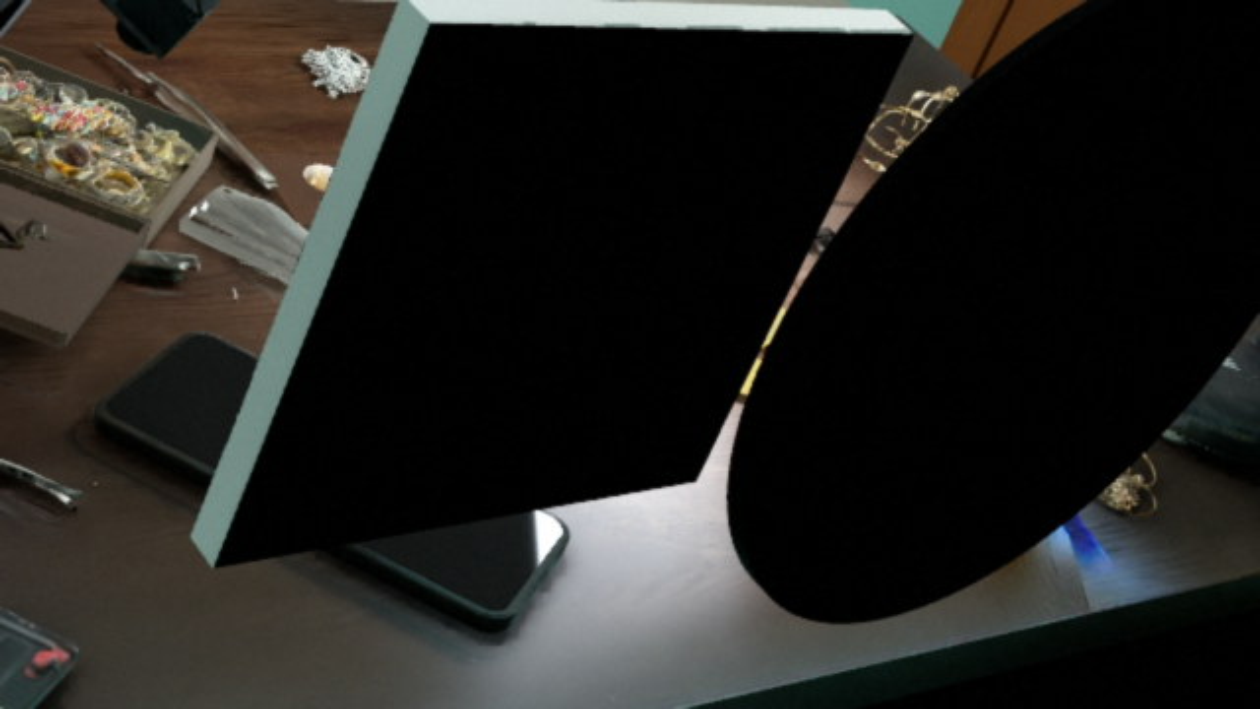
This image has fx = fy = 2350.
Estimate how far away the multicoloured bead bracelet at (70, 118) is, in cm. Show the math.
Real span ≈ 3.8 cm
Opposite edges: (27, 118), (117, 118)
Span in pixels = 117 − 27 = 90 px
Distance from the camera = focal length × real span / span in pixels = 2350 × 3.8 / 90 = 99.2 cm
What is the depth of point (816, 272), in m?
0.674
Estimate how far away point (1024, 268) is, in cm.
73.5
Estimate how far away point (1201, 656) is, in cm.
120.5
